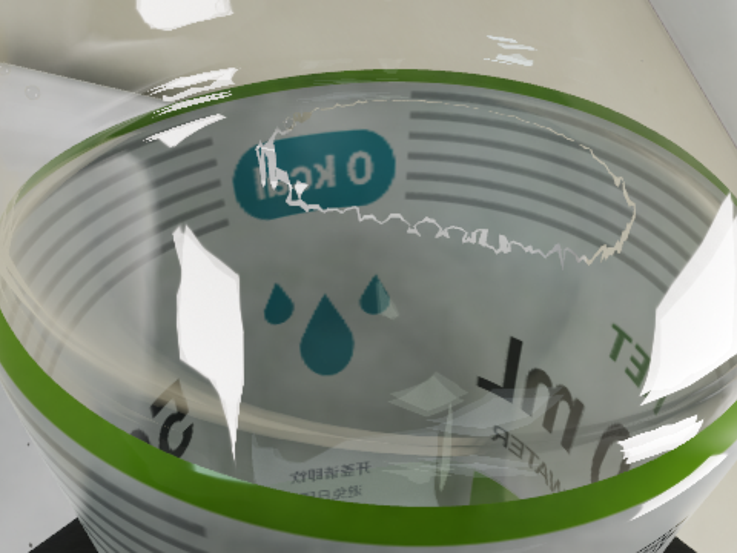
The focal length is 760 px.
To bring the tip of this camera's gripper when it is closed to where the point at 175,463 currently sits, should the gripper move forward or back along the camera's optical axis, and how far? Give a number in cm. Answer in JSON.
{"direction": "back", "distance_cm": 7.6}

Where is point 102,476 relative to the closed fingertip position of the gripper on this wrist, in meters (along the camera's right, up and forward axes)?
(-0.017, 0.026, -0.073)

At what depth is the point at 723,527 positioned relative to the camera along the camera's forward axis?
0.424 meters

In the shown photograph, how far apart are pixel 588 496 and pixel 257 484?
0.019 m

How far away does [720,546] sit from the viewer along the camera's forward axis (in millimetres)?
421

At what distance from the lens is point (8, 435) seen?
0.576 feet

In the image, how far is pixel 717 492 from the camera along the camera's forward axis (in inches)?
16.52

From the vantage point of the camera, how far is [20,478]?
17.7 cm

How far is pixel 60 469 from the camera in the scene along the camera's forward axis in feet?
0.173

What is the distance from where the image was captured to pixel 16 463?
177 mm

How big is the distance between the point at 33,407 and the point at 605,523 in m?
0.038

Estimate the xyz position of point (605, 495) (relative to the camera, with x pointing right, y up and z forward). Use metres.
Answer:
(0.014, -0.013, 0.044)

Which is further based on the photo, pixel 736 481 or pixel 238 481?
pixel 736 481

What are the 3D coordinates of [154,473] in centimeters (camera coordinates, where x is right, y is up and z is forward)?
(-1.3, -1.2, 4.6)

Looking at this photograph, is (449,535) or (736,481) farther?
(736,481)

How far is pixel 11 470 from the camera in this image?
17.6 cm

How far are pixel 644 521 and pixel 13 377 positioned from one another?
43 mm

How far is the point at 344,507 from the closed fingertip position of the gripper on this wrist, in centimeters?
8.2

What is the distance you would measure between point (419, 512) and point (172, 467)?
0.049 feet

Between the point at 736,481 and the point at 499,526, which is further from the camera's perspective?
the point at 736,481

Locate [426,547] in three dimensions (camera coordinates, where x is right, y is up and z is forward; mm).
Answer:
(3, -16, 43)

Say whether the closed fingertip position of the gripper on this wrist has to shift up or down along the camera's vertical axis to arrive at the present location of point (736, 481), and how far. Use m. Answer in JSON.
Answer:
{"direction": "down", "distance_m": 0.080}

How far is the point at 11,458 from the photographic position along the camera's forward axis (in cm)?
17.6

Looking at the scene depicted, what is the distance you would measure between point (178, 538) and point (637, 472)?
29 mm
